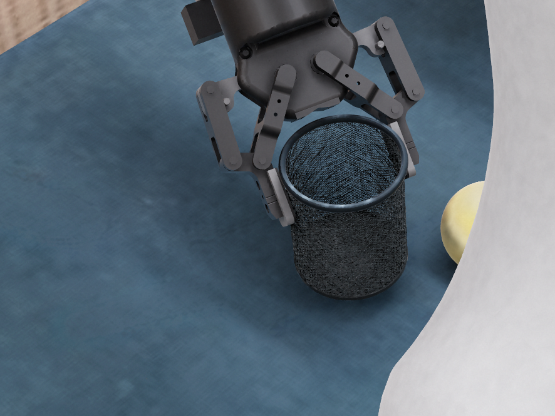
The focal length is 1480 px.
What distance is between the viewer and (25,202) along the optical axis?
110.1cm

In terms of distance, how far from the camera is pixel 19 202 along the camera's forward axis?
110.1cm

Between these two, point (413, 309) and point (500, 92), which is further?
point (413, 309)

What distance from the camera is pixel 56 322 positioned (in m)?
1.016

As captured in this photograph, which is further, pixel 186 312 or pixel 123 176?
pixel 123 176

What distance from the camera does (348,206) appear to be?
3.011 ft

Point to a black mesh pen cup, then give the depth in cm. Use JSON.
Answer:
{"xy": [341, 262], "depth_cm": 96.2}

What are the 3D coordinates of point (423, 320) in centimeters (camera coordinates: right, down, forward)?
(10.0, 7.7, 100.8)

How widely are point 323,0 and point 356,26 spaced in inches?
11.76

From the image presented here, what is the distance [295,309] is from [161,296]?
0.311ft

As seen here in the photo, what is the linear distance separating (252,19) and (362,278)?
0.611 feet

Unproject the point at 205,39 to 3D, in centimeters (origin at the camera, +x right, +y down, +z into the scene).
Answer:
(-5.0, -11.7, 102.0)

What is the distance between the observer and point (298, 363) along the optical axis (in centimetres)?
98.5

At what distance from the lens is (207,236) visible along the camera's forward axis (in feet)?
3.511

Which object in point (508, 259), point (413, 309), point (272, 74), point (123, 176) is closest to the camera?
point (508, 259)

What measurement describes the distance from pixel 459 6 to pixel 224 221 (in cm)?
31.6

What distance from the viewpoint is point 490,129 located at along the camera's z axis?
114.3 cm

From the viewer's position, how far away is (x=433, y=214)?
107.9 cm
